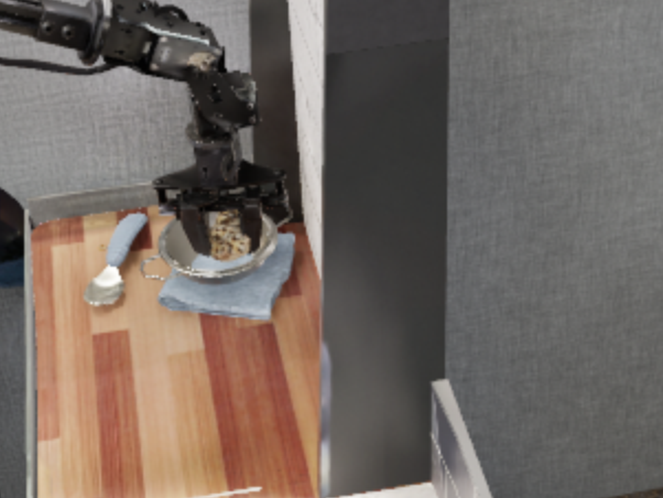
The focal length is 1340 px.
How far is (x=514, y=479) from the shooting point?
156.2cm

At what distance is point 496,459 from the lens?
1.539m

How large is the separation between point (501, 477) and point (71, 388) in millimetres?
675

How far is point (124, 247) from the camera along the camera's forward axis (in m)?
1.152

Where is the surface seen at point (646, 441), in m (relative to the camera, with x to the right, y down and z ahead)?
(0.369, 0.226, 1.572)

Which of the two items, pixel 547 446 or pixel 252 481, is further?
pixel 547 446

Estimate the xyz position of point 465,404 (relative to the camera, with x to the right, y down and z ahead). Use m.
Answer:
(0.149, 0.172, 1.483)

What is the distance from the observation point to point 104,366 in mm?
1054

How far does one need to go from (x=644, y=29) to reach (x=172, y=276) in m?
0.516

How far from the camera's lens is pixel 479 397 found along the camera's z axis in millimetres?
1482

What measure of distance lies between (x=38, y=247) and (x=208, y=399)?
0.861 ft

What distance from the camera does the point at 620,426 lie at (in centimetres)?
155.0

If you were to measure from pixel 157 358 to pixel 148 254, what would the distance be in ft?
0.455

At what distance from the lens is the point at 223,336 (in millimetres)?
1078

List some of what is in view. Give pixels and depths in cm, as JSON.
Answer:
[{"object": "silver metal pot", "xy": [177, 254], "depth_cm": 113.7}, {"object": "spoon", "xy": [106, 285], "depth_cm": 113.2}]

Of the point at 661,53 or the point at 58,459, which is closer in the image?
the point at 58,459

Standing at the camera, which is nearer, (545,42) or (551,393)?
(545,42)

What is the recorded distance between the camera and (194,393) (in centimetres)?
102.5
